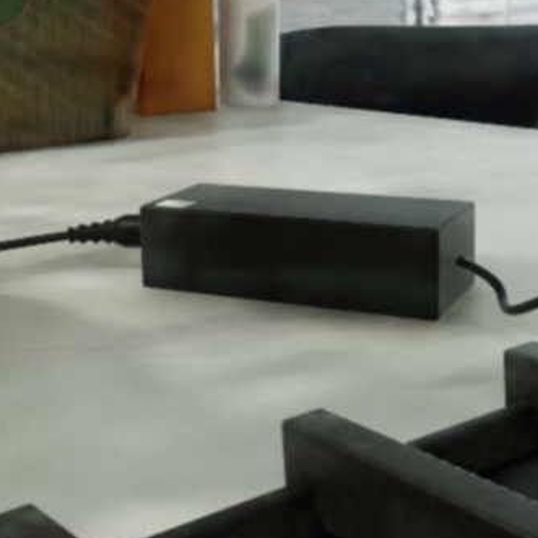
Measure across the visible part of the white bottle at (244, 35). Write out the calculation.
Physical span ≈ 5.0 cm
Edges: (217, 35), (279, 35)
Span in the image = 279 - 217 = 62 px
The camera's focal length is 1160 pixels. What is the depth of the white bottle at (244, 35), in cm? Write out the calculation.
Distance = focal length * physical span / span in the image = 1160 * 5.0 / 62 = 93.5 cm
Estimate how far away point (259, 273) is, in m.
0.399
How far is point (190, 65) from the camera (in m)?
0.919
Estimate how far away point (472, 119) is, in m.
1.115
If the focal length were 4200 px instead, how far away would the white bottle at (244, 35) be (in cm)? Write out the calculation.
Distance = focal length * physical span / span in the image = 4200 * 5.0 / 62 = 338.7 cm
